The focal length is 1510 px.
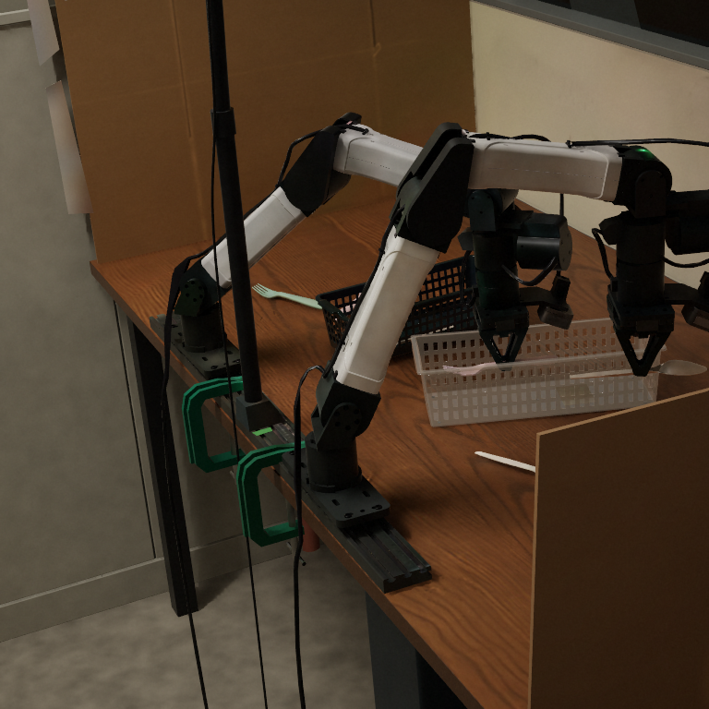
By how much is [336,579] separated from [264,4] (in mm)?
1164

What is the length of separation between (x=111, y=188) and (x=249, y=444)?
83.4cm

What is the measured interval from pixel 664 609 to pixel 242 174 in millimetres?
1626

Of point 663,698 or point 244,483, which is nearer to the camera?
point 663,698

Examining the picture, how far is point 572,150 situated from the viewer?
5.670 ft

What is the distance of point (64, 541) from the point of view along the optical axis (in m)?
2.981

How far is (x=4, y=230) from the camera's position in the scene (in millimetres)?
2711

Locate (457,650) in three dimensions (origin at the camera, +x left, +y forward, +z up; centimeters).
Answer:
(-10.9, 160.5, -31.4)

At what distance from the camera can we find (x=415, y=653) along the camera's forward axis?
2.220 meters

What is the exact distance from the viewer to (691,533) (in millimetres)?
1369

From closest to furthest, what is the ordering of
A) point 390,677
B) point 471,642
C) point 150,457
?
point 471,642
point 390,677
point 150,457

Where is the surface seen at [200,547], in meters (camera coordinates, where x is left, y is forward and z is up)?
(0.316, 3.111, -0.398)

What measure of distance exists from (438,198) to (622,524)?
509mm

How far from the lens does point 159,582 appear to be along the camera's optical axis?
309.8 centimetres

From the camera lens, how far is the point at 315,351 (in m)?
2.342

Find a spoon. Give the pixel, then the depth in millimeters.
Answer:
[680, 366], 1854 millimeters

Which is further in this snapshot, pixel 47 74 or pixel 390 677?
pixel 47 74

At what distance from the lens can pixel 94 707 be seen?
2779 millimetres
